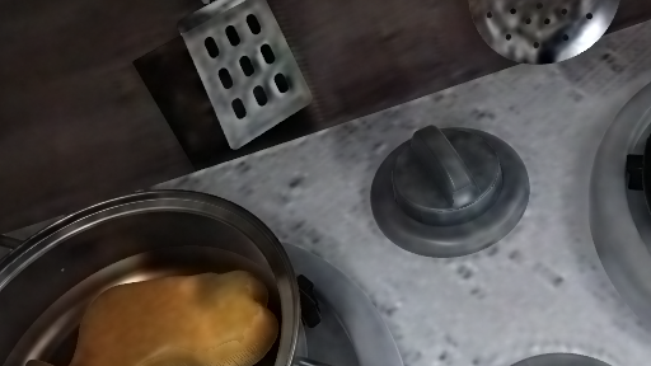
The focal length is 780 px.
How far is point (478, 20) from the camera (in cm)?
25.5
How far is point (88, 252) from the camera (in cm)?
22.7
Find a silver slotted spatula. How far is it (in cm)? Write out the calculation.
Pixel: (216, 24)
Edges: (213, 2), (273, 125)
Size in pixels = sqrt((273 - 213)**2 + (125 - 2)**2) = 137 px
Physical size ~ 4.3 cm
Depth = focal length * physical size / size in pixels = 780 * 4.3 / 137 = 24.5 cm
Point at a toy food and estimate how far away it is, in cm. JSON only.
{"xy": [136, 353], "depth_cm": 20.0}
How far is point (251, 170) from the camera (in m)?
0.29
